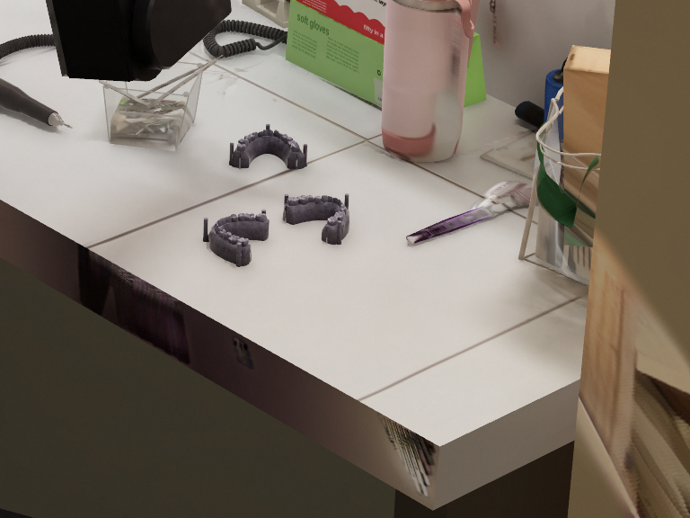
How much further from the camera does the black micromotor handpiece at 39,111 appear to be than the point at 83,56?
Roughly 63 centimetres.
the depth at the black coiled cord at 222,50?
Roughly 325 centimetres.
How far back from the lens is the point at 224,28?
Roughly 332 centimetres.
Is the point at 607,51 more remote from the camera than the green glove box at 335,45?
Nope.
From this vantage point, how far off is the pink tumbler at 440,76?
Roughly 298 centimetres.
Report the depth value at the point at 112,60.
Roughly 242 centimetres.
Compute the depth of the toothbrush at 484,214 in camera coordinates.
Roughly 291 centimetres.
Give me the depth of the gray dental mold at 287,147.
Roughly 301 centimetres.
